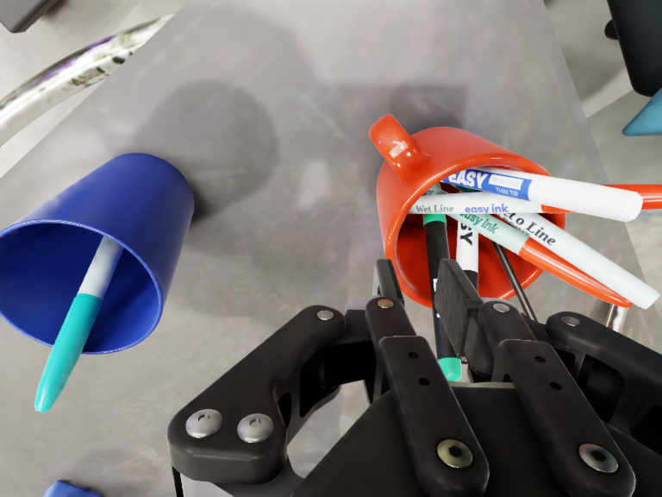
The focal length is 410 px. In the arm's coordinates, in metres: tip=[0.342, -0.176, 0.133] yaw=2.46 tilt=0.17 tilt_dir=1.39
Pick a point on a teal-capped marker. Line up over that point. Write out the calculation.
Teal-capped marker: at (90, 284)
Where the gripper would land: (394, 234)
Error right in the picture ~ -0.151 m
Error up in the picture ~ -0.026 m
Picture right, in the arm's axes = (cos(yaw), sin(yaw)) = (cos(2.46), sin(2.46)) = (-0.777, 0.630)
Picture up, in the arm's axes = (-sin(yaw), cos(yaw)) = (-0.630, -0.777)
Move = error right * picture right + error up * picture up = -0.151 * (-0.777, 0.630) + (-0.026) * (-0.630, -0.777) = (0.134, -0.075) m
Goal = tip + move = (0.342, -0.176) + (0.134, -0.075) = (0.476, -0.251) m
Distance to move = sqrt(0.134**2 + (-0.075)**2) = 0.154 m
Already lined up (within 0.02 m)? 0.154 >= 0.02, so no
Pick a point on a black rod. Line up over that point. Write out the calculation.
Black rod: at (514, 278)
Where the gripper would land: (394, 234)
Error right in the picture ~ 0.070 m
Error up in the picture ~ -0.029 m
Picture right, in the arm's axes = (cos(yaw), sin(yaw)) = (cos(2.46), sin(2.46)) = (-0.777, 0.630)
Picture up, in the arm's axes = (-sin(yaw), cos(yaw)) = (-0.630, -0.777)
Move = error right * picture right + error up * picture up = 0.070 * (-0.777, 0.630) + (-0.029) * (-0.630, -0.777) = (-0.036, 0.067) m
Goal = tip + move = (0.342, -0.176) + (-0.036, 0.067) = (0.306, -0.109) m
Distance to move = sqrt((-0.036)**2 + 0.067**2) = 0.076 m
Already lined up (within 0.02 m)? 0.076 >= 0.02, so no
